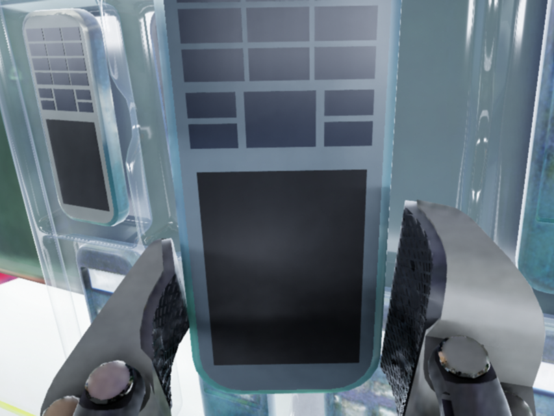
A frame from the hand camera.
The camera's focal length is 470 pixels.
(1) The spot at (165, 351) — depth (metres)? A rough figure will do.
Solution: 0.11
(2) How much distance separates the camera from the spot at (373, 229) (metres)? A rough figure will do.
Solution: 0.11
(3) the depth at the spot at (443, 251) (metres)? A rough figure will do.
Solution: 0.09
(4) What is the distance between the camera and the spot at (314, 108) (metres)? A rough figure will do.
Solution: 0.10
(5) How far is the spot at (118, 367) from where the picture was taken (metres)? A rough figure will do.
Solution: 0.08
(6) Which object lies further away from the lens, the spot at (375, 398) or the spot at (379, 159)?
Solution: spot at (375, 398)
